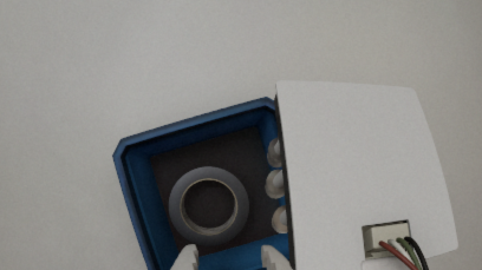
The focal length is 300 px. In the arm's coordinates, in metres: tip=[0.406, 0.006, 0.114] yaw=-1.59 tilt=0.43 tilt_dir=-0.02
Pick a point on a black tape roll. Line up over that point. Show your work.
Black tape roll: at (222, 177)
Going straight down, the gripper lands at: (226, 219)
Error right in the picture ≈ -0.004 m
Error up in the picture ≈ 0.034 m
Picture right, in the arm's axes = (cos(yaw), sin(yaw)) = (cos(-1.59), sin(-1.59)) = (-0.019, -1.000)
Picture up, in the arm's axes = (-sin(yaw), cos(yaw)) = (1.000, -0.019)
Move = error right × picture right + error up × picture up = -0.004 × (-0.019, -1.000) + 0.034 × (1.000, -0.019) = (0.034, 0.003) m
New position = tip + move = (0.406, 0.006) + (0.034, 0.003) = (0.440, 0.009) m
Distance to move = √(0.034² + 0.003²) = 0.034 m
Lined up before moving (within 0.02 m)? 0.034 ≥ 0.02, so no
